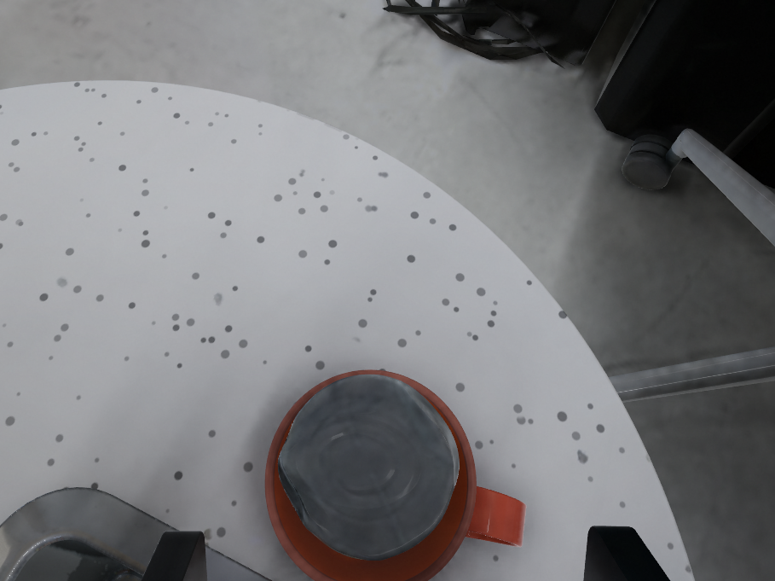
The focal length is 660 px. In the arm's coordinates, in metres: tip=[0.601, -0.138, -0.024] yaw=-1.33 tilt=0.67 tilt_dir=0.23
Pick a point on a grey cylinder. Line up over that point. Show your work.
Grey cylinder: at (358, 461)
Spot straight below the gripper: (386, 553)
Gap right in the image ≈ -0.006 m
Gap up in the image ≈ 0.020 m
Image right, in the arm's axes = (cos(yaw), sin(yaw)) = (cos(-1.33), sin(-1.33)) = (0.238, -0.971)
Image up, in the arm's axes = (-sin(yaw), cos(yaw)) = (0.971, 0.238)
Move = gap right × image right + gap up × image up = -0.006 × (0.238, -0.971) + 0.020 × (0.971, 0.238) = (0.018, 0.011) m
New position = tip + move = (0.601, -0.138) + (0.018, 0.011) = (0.619, -0.127) m
Length of the move = √(0.018² + 0.011²) = 0.021 m
Lined up already (within 0.02 m)? 0.021 ≥ 0.02, so no
